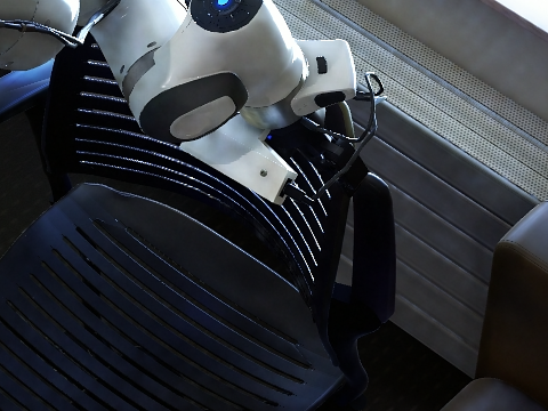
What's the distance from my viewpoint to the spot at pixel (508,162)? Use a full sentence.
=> The spot at pixel (508,162) sits 9.6 ft from the camera.
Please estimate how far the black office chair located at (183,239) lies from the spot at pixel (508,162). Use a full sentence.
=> A string stretched from the black office chair located at (183,239) to the spot at pixel (508,162) would measure 1.5 ft.
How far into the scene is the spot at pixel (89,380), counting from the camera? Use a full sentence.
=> Along the camera's viewing axis, the spot at pixel (89,380) is 9.5 ft out.
